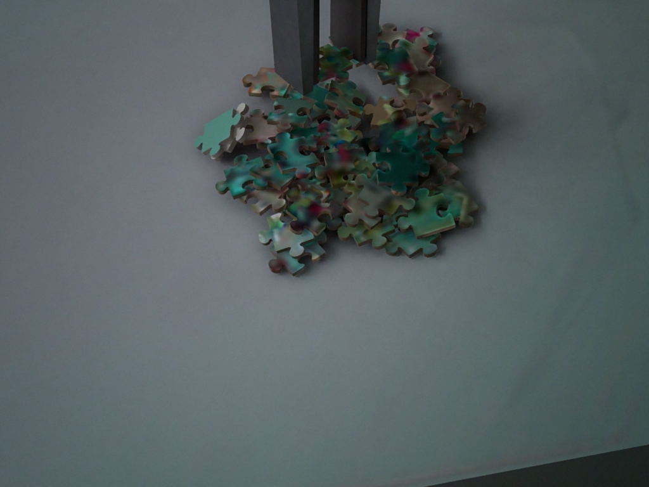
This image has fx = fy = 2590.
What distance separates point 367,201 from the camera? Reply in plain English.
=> It's about 84.1 cm away.
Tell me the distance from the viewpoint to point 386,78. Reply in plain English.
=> Somewhere near 87.8 cm.
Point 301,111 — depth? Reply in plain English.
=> I'd say 87.4 cm.
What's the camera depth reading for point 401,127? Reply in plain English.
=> I'd say 86.5 cm.
